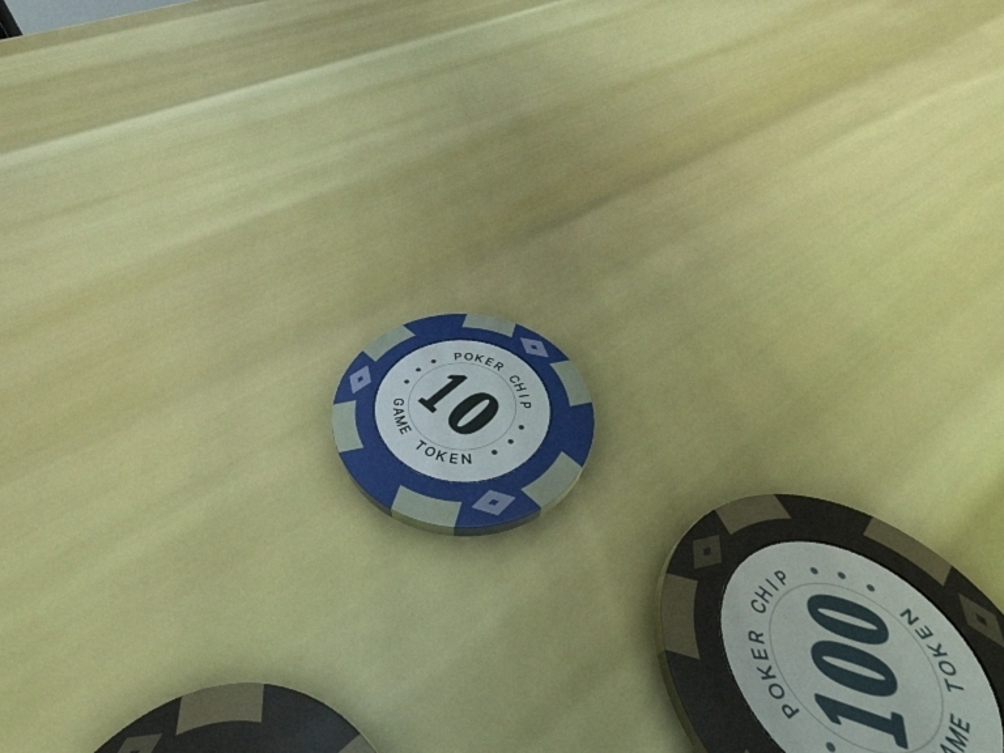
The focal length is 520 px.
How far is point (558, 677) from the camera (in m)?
0.060
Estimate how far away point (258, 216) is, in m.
0.120
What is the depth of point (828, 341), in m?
0.091
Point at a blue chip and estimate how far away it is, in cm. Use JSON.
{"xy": [473, 456], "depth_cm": 7.5}
